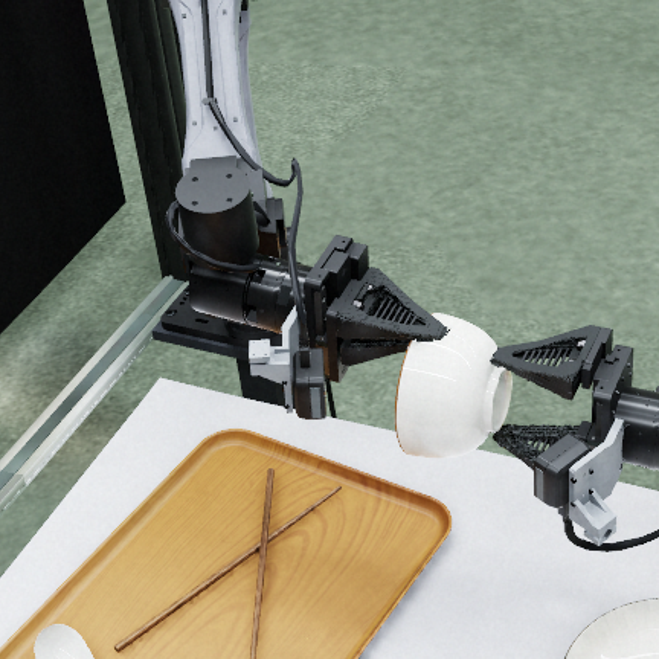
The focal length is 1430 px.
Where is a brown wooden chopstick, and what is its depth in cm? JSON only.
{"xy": [160, 618], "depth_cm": 117.8}
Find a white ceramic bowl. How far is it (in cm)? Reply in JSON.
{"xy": [430, 400], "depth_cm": 107.5}
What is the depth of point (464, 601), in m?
1.181
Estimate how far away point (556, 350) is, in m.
1.080
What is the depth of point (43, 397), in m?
2.383
